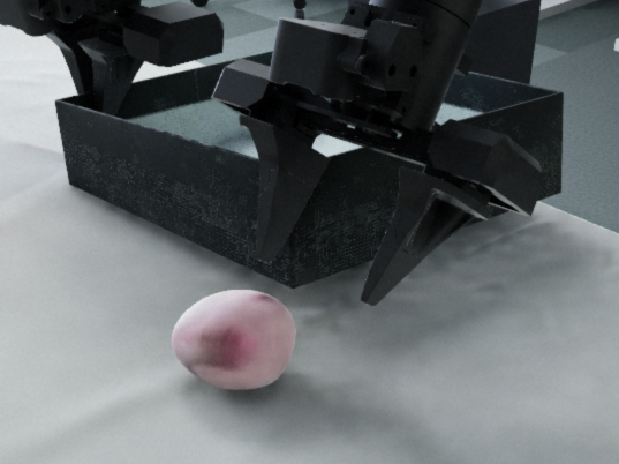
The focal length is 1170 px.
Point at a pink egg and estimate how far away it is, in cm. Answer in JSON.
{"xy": [239, 335], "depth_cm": 61.2}
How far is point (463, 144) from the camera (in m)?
0.565
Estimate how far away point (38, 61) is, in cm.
109.3
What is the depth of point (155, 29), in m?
0.764
